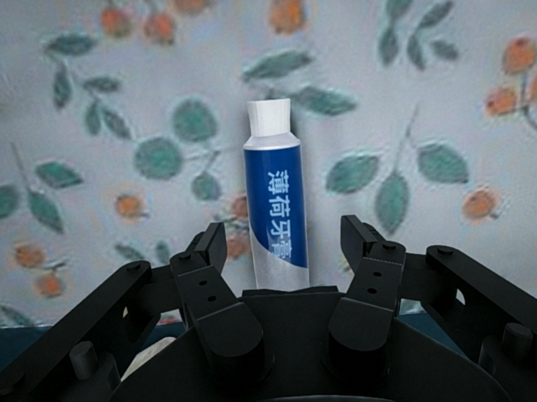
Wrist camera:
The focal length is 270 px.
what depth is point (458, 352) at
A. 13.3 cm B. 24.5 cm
B.
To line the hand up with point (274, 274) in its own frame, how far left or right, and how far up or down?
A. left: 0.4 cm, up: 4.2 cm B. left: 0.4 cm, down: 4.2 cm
B.
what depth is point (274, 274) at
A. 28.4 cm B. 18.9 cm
B.
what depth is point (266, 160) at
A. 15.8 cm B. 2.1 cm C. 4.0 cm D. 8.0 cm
A.
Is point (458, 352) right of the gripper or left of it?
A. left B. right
B.
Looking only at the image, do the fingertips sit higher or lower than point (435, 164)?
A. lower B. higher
A.
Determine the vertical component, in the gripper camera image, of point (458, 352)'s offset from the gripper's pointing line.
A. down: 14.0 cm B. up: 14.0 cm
A.
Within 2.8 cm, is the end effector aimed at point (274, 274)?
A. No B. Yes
A.
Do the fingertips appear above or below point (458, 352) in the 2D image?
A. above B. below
A.
